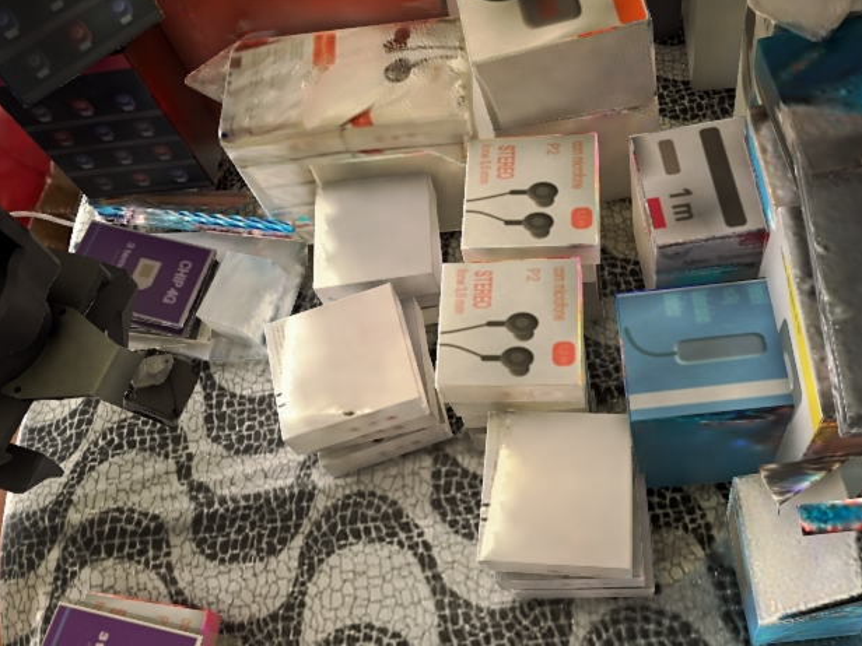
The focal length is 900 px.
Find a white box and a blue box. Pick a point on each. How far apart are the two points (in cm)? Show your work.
White box: at (559, 580), depth ≈ 44.2 cm
Blue box: at (710, 427), depth ≈ 44.0 cm
Gap across the image ≈ 10.6 cm
Depth gap = 44.2 − 44.0 = 0.2 cm
Straight-line distance = √(gap across the image² + depth gap²) = √(10.6² + 0.2²) = 10.6 cm
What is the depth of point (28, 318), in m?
0.388
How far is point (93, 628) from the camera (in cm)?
49.2
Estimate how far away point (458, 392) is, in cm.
45.5
